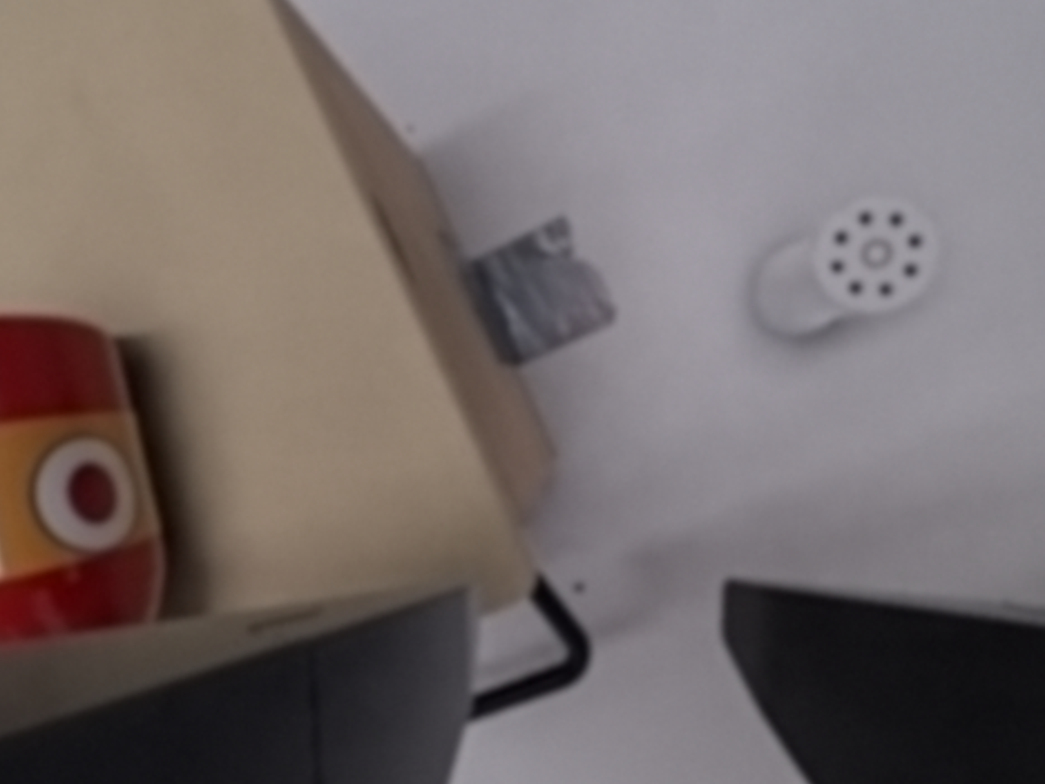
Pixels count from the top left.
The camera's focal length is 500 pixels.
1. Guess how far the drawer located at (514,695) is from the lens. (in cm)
15.6 centimetres
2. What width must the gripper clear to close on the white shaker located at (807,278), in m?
0.027 metres
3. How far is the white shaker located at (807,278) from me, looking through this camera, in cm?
13.6 centimetres
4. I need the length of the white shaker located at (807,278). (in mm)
57 millimetres
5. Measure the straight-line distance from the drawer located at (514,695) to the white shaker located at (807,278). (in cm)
14.8 centimetres
